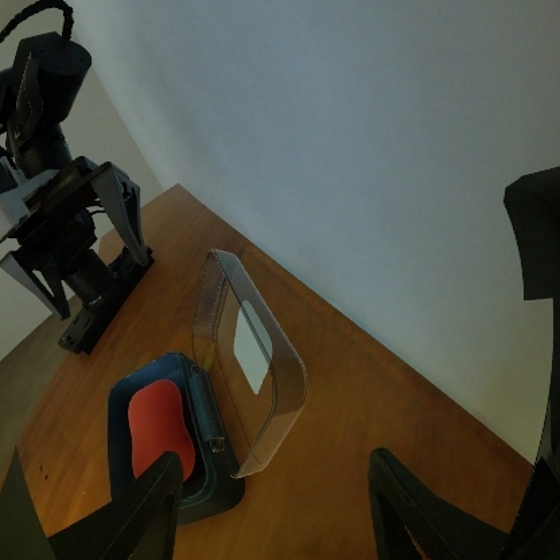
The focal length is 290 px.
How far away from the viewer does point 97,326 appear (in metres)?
0.321

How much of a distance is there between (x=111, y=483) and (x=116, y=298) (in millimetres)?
268

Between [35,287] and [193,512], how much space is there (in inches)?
8.34

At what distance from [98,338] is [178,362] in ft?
0.624

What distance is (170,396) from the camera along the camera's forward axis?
18.5 cm

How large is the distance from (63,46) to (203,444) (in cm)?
31.3

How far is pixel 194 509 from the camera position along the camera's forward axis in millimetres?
124

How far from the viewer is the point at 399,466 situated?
0.253ft

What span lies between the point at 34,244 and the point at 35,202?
54mm

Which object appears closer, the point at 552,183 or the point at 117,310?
the point at 552,183

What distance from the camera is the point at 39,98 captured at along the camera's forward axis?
5.09 inches

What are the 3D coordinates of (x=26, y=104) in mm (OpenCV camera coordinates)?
(-203, -138, 136)

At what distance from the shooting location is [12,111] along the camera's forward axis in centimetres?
15.8

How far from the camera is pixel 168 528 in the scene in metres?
0.068

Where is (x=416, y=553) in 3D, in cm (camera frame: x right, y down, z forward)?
(4.7, 9.5, 6.0)

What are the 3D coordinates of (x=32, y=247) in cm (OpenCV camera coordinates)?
(-23.3, -2.7, 20.2)

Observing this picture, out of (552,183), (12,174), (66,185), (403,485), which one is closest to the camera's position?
(552,183)

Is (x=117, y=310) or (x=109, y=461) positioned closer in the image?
(x=109, y=461)

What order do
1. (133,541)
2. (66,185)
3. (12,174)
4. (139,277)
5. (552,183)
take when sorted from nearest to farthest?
(552,183) → (133,541) → (12,174) → (66,185) → (139,277)

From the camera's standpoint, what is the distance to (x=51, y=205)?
0.170 meters

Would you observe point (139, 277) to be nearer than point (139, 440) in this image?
No

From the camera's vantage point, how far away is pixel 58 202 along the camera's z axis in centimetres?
17.1

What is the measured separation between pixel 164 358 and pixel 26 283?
5.57 inches
